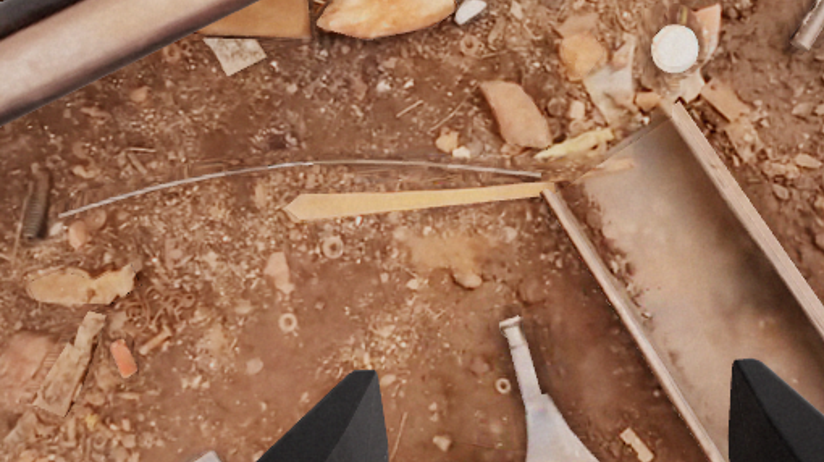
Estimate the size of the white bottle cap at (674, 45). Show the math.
True size ~ 3.7 cm
Endpoints: (674, 24), (674, 72)
Size in pixels = 72 - 24 = 48 px
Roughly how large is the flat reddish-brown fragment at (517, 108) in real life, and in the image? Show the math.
True size ~ 5.5 cm
Endpoints: (508, 82), (531, 146)
Size in pixels = sqrt((531 - 508)**2 + (146 - 82)**2) = 68 px
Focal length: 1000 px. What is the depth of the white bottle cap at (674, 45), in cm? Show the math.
Distance = focal length * true size / size in pixels = 1000 * 3.7 / 48 = 77.1 cm
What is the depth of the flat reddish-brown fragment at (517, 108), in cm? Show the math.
Distance = focal length * true size / size in pixels = 1000 * 5.5 / 68 = 80.9 cm
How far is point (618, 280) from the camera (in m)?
0.729
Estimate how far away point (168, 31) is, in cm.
26.4
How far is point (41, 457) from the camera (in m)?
0.787
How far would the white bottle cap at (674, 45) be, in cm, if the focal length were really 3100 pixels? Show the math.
Distance = focal length * true size / size in pixels = 3100 * 3.7 / 48 = 239.0 cm
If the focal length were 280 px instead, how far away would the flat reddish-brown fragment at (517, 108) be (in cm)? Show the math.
Distance = focal length * true size / size in pixels = 280 * 5.5 / 68 = 22.6 cm
